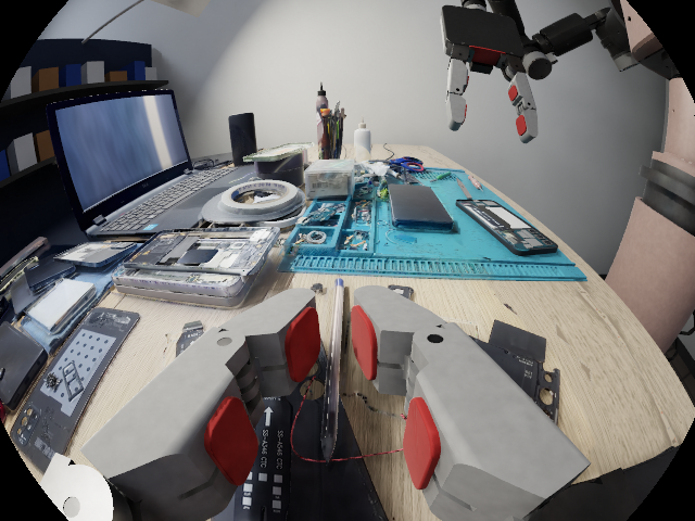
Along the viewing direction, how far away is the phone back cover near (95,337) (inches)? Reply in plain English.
The distance between the camera and the phone back cover near (95,337) comes out to 5.6 inches.
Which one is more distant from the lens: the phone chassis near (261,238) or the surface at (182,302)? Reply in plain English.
Of the phone chassis near (261,238) and the surface at (182,302), the one sitting further away is the phone chassis near (261,238).
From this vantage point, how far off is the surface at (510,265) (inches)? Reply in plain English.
Measured from the camera, the surface at (510,265) is 8.8 inches away.
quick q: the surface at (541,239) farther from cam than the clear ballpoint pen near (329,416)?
yes
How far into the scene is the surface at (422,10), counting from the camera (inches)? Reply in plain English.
The range from the camera to the surface at (422,10) is 28.2 inches.
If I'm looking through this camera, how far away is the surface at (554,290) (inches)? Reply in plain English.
The photo places the surface at (554,290) at a depth of 7.5 inches.
